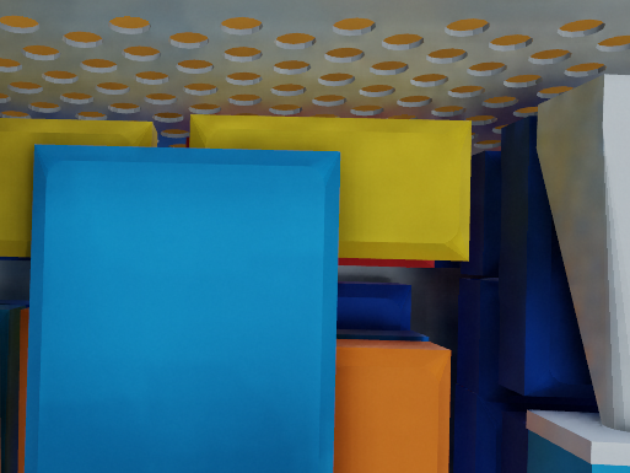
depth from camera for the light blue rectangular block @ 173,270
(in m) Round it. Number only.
0.18
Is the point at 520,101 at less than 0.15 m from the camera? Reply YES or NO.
NO.
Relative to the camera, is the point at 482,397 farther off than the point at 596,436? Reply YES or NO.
YES.
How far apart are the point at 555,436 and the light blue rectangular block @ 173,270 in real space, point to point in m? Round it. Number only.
0.08
